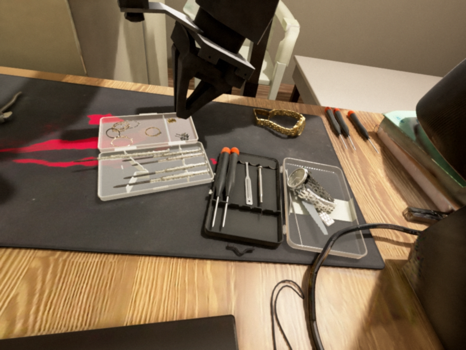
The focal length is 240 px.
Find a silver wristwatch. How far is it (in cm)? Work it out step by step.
Position in the image: (299, 183)
Opposite edges: (293, 171), (328, 212)
Span in pixels = √((328 - 293)² + (212 - 171)²) = 54 px
True span ≈ 5.9 cm
Distance = focal length · true span / span in pixels = 240 · 5.9 / 54 = 26.2 cm
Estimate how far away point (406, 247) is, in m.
0.26
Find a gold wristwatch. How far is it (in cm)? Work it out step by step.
Position in the image: (300, 127)
Opposite edges: (253, 114), (304, 126)
Span in pixels = √((304 - 253)² + (126 - 114)²) = 52 px
True span ≈ 8.0 cm
Distance = focal length · true span / span in pixels = 240 · 8.0 / 52 = 36.9 cm
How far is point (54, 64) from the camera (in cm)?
44.4
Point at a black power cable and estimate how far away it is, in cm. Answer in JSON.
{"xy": [313, 326], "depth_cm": 18.6}
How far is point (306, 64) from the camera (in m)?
1.69
